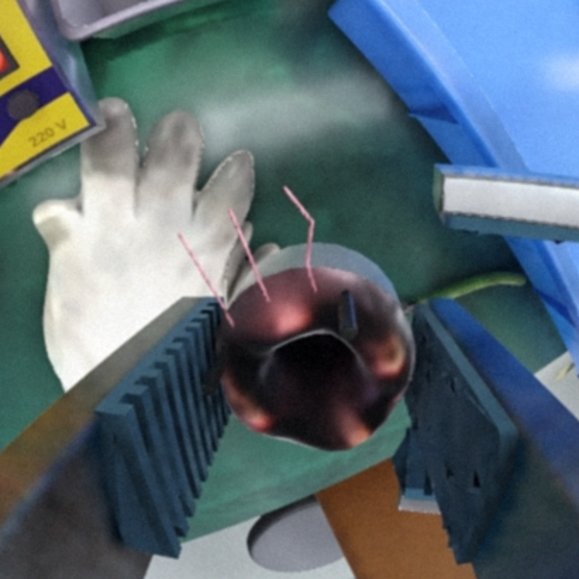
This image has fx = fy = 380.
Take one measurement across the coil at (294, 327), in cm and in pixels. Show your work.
Physical size ≈ 3.2 cm
Edges: (214, 363), (391, 284)
Apparent size = √((391 − 214)² + (363 − 284)²) = 194 px
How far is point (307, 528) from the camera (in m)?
0.743
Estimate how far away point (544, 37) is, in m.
0.220
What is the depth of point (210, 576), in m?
1.399
